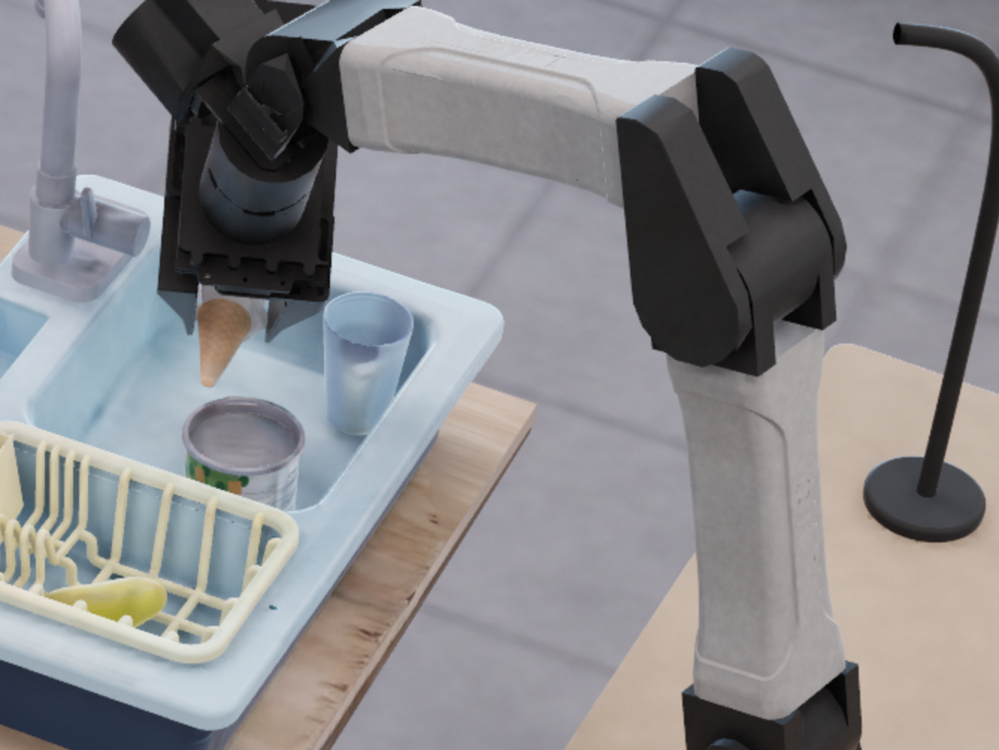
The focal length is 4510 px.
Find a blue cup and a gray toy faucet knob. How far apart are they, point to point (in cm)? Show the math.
Blue cup: pixel (365, 390), depth: about 249.5 cm
Gray toy faucet knob: pixel (84, 224), depth: about 247.2 cm
Offset across the image: about 17.8 cm
Depth offset = 249.5 - 247.2 = 2.3 cm
Distance = sqrt(offset across the image^2 + depth offset^2) = sqrt(17.8^2 + 2.3^2) = 17.9 cm
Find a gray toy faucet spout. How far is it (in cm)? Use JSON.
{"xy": [69, 47], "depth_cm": 242.6}
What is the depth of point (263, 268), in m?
2.39
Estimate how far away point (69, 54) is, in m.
2.43
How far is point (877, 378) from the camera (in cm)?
271.7
